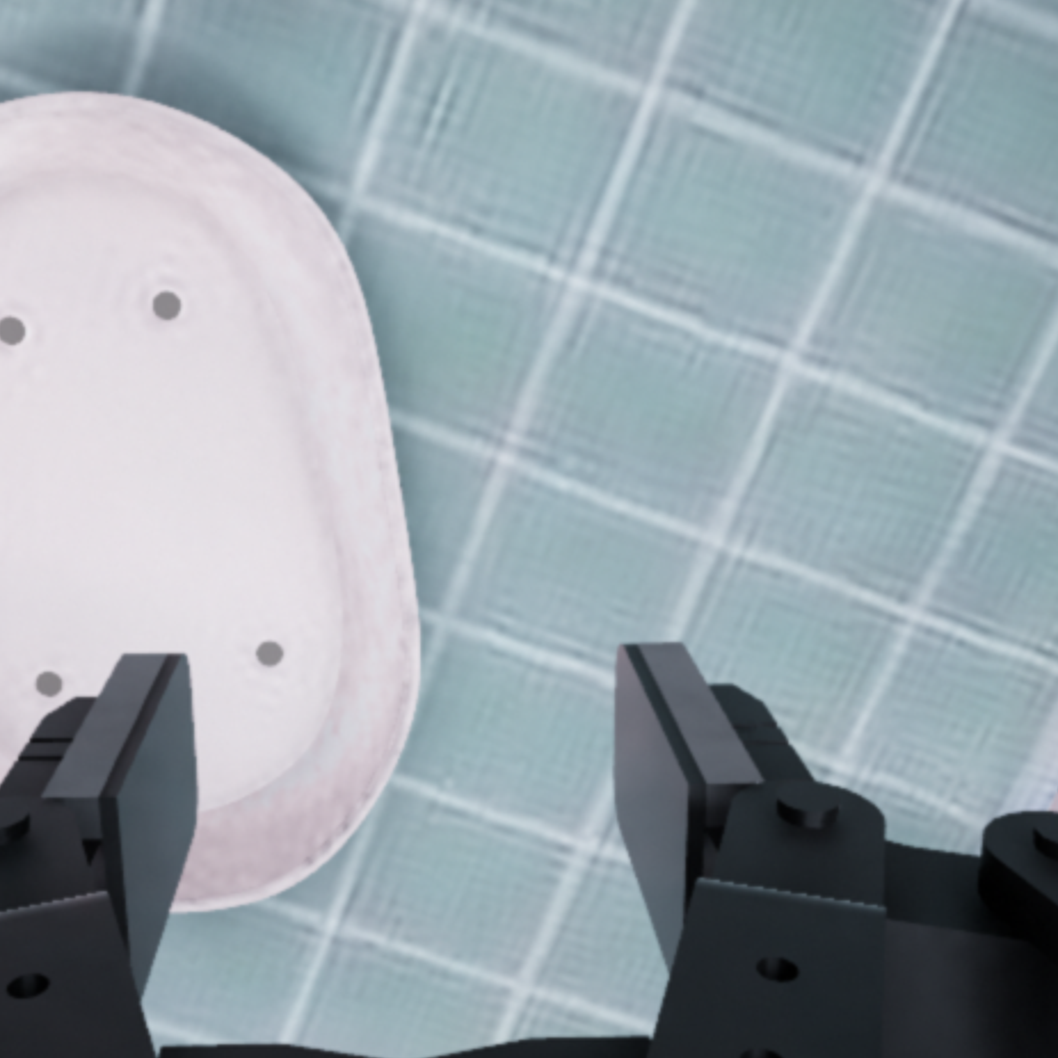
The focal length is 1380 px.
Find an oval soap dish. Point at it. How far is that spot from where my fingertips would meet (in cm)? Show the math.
Where the fingertips would meet: at (405, 742), depth ≈ 15.3 cm
Oval soap dish: at (7, 357), depth ≈ 27.7 cm
Forward = object depth - fingertip depth = 27.7 - 15.3 = 12.4 cm
Right of the fingertips ≈ -8.0 cm
Down from the fingertips ≈ -5.6 cm
Total distance = √(forward² + right² + down²) = √(12.4² + (-8.0)² + (-5.6)²) = 15.8 cm
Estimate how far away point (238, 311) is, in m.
0.275
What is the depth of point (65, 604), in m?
0.291
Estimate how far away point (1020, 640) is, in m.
0.298
